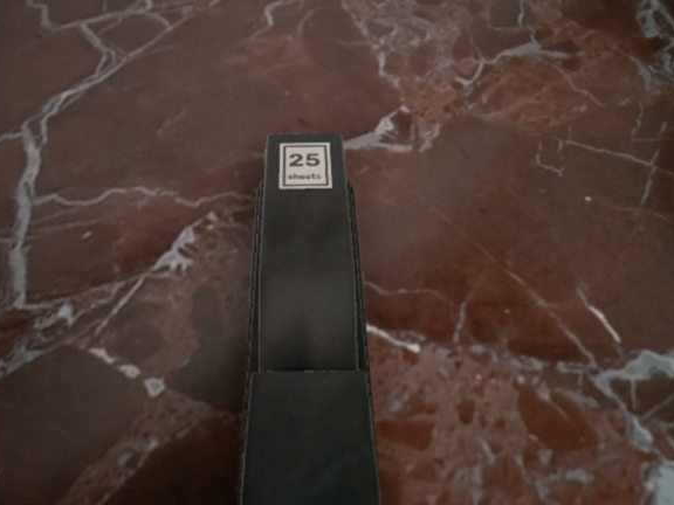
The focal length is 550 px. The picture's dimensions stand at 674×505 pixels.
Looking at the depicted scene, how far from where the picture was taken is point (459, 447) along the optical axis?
15.9cm

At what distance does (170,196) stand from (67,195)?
0.125 feet

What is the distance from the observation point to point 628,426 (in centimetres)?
16.4

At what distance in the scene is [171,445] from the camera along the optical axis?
0.509ft

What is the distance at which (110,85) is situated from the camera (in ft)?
0.737

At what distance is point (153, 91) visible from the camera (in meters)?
0.224

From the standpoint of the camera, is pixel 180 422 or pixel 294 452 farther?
pixel 180 422

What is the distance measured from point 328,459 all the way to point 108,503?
3.03 inches

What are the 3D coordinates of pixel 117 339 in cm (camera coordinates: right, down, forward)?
(-6.9, 2.8, 17.0)

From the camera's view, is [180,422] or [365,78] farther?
[365,78]

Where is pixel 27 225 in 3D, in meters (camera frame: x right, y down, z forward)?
(-0.110, -0.010, 0.190)

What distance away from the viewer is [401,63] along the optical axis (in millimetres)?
236

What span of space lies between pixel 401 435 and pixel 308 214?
0.226 ft

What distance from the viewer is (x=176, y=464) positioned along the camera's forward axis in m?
0.153

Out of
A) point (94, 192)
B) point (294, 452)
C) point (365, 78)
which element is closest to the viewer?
point (294, 452)

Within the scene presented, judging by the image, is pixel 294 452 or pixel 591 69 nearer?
pixel 294 452

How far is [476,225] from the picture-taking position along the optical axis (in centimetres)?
19.7

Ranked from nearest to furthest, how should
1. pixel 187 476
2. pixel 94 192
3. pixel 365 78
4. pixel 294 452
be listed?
pixel 294 452 → pixel 187 476 → pixel 94 192 → pixel 365 78

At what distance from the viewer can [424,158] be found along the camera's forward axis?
0.692 ft

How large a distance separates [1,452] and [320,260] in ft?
0.353

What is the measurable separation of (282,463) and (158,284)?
0.304ft

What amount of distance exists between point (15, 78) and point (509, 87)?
0.207 m

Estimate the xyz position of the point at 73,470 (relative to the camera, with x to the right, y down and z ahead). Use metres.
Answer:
(-0.074, 0.061, 0.151)
